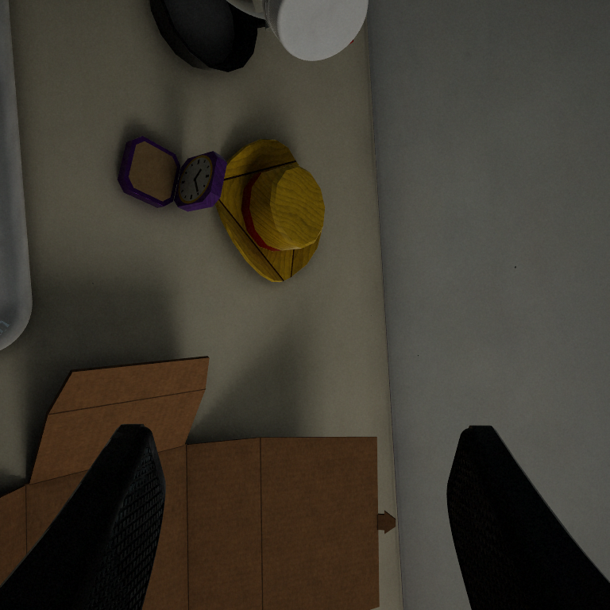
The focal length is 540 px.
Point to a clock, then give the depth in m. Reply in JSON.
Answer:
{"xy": [207, 171], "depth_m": 0.401}

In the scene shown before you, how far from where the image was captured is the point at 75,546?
0.261ft

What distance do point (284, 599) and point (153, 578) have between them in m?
0.119

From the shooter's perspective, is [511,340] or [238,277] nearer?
[238,277]

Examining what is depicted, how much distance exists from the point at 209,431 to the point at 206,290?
0.120 metres

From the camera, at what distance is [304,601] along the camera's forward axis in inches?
18.44

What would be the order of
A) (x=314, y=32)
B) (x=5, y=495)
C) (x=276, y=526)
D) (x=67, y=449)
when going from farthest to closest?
(x=276, y=526), (x=67, y=449), (x=5, y=495), (x=314, y=32)

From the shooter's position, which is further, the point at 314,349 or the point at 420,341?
the point at 420,341

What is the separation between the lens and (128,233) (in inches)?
15.79

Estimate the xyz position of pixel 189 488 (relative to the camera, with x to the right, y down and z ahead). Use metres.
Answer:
(-0.093, 0.148, 0.436)

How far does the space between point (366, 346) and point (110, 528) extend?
0.566 metres

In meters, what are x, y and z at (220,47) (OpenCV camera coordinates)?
(-0.073, -0.223, 0.467)

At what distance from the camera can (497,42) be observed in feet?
1.819

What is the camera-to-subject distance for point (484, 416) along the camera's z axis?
0.603 meters

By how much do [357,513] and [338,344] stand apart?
18.3cm

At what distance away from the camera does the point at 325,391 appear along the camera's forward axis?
579 mm

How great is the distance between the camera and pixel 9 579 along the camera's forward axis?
0.075 metres

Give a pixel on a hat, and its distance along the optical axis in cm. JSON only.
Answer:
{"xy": [282, 225], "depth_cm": 46.7}

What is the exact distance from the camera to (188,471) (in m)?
0.436
